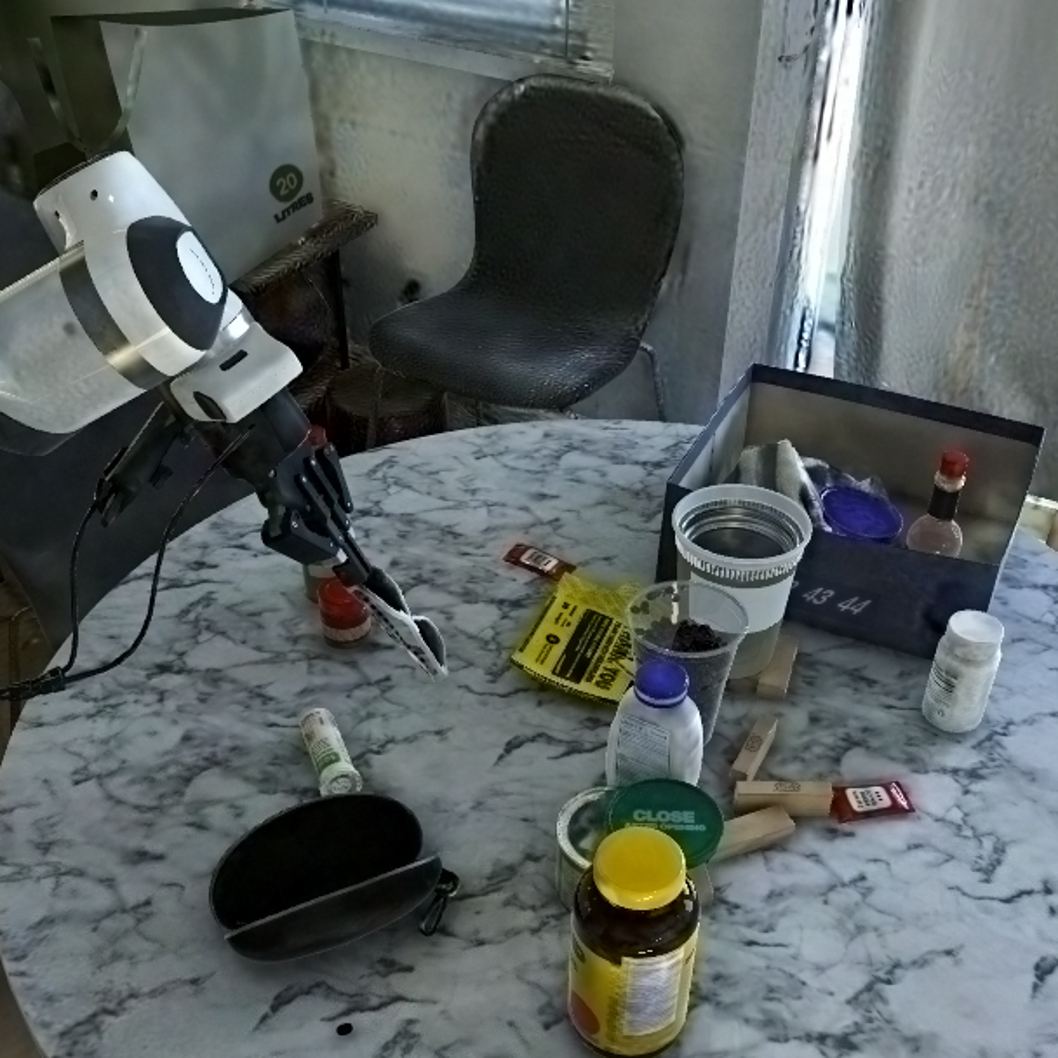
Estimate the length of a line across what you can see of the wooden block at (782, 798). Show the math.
Real size ≈ 7.6 cm
Opposite edges: (734, 798), (831, 798)
Size in the image = 831 − 734 = 97 px
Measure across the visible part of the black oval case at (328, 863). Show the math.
Real size ≈ 11.1 cm
Opposite edges: (317, 797), (343, 944)
Size in the image = √((343 − 317)² + (944 − 797)²) = 149 px
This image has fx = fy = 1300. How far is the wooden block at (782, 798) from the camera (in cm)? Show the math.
Distance from the camera = focal length × real size / size in the image = 1300 × 7.6 / 97 = 101.9 cm
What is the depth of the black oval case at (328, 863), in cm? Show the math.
Distance from the camera = focal length × real size / size in the image = 1300 × 11.1 / 149 = 96.8 cm
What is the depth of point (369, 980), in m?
0.907
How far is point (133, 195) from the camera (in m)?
0.840
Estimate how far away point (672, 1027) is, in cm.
84.9
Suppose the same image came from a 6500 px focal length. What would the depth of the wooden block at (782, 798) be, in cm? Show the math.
Distance from the camera = focal length × real size / size in the image = 6500 × 7.6 / 97 = 509.3 cm
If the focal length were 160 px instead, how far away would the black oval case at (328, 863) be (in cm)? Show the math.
Distance from the camera = focal length × real size / size in the image = 160 × 11.1 / 149 = 11.9 cm
